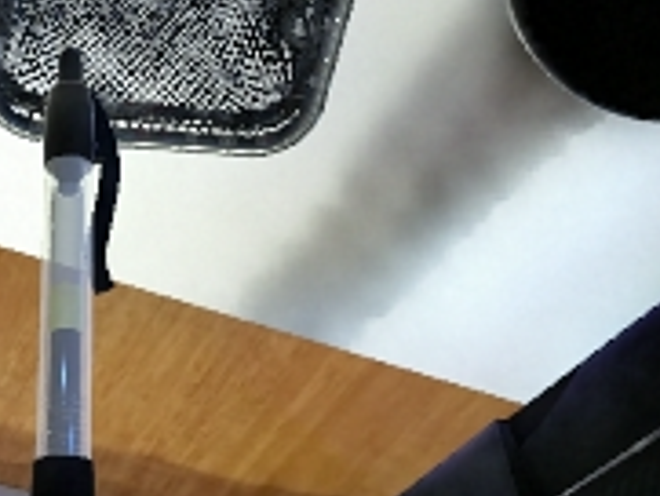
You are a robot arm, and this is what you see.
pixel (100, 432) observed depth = 166.7 cm.
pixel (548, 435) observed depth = 39.0 cm.
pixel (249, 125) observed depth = 28.4 cm.
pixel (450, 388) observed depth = 174.1 cm.
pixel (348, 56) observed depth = 40.7 cm.
